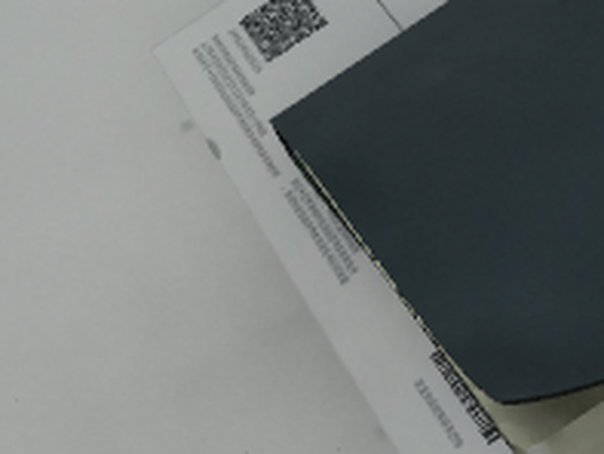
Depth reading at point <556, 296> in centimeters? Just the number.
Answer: 20.5
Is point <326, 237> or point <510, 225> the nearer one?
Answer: point <510, 225>
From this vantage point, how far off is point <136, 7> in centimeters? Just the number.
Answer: 47.2
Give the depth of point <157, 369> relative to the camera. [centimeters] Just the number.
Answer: 38.4
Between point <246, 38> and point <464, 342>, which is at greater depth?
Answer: point <246, 38>
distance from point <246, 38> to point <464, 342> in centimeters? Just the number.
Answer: 18.2
